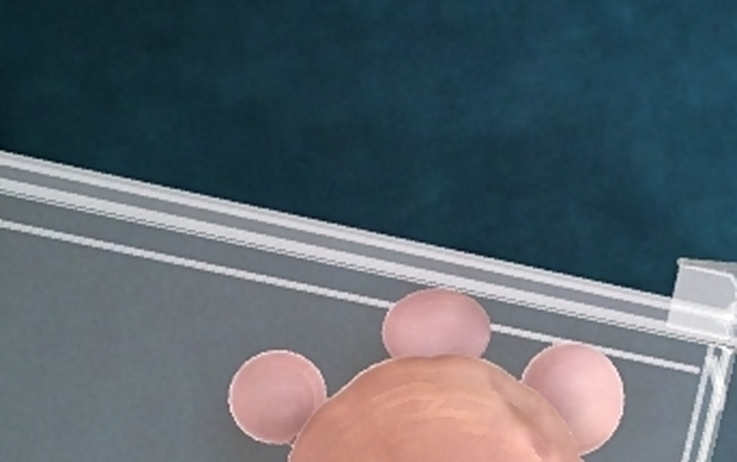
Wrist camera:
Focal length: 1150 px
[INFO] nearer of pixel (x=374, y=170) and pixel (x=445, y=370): Pixel (x=445, y=370).
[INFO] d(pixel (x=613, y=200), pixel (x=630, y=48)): 2.5cm.
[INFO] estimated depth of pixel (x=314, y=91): 18.6cm.
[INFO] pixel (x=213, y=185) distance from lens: 18.6cm.
